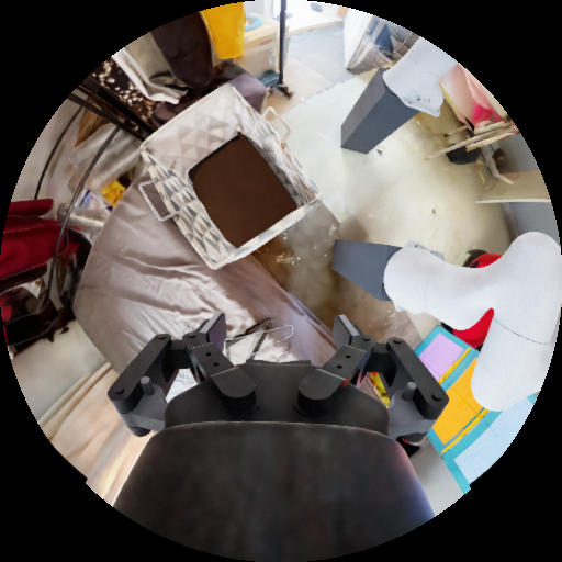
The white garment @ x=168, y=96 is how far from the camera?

31.3 centimetres

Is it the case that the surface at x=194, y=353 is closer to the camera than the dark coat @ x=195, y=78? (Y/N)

Y

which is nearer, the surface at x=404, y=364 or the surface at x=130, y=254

The surface at x=404, y=364

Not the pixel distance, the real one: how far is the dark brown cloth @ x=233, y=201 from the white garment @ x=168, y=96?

42.2 centimetres

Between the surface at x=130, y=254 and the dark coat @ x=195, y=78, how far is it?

60.0 centimetres

